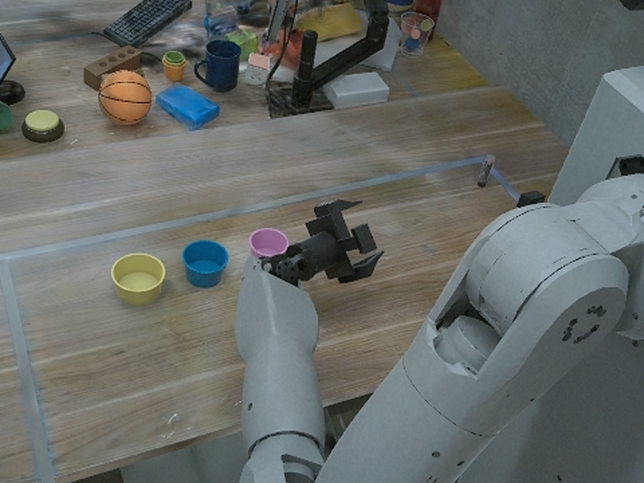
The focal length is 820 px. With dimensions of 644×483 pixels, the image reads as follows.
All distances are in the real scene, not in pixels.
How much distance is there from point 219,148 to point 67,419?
2.339 feet

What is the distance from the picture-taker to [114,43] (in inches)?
80.62

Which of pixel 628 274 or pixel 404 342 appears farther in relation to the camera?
pixel 404 342

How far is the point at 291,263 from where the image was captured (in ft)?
4.032

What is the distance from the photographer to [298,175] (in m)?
1.705

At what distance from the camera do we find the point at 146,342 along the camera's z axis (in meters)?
1.339

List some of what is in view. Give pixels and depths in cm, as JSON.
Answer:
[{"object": "orange toy basketball", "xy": [121, 98], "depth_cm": 173.0}, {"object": "black keyboard", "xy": [124, 27], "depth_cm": 205.8}, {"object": "blue stacking cup", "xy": [200, 254], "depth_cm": 147.3}, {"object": "yellow stacking cup", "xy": [145, 277], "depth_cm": 143.4}, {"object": "blue block", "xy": [191, 114], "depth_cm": 183.3}]

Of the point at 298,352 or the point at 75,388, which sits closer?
the point at 298,352

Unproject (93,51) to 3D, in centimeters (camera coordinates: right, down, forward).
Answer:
(-56.5, -46.9, 200.8)

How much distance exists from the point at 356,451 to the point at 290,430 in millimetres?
210

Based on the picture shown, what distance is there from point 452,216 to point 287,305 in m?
0.638

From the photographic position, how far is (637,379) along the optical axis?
83.6cm

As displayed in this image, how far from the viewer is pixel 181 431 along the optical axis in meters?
1.230

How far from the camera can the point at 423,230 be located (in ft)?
5.372

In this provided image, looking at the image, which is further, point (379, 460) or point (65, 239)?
point (65, 239)

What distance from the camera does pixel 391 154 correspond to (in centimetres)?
180.1

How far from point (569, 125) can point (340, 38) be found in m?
0.667

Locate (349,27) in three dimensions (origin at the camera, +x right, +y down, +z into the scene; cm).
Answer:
(7.5, -58.6, 224.2)
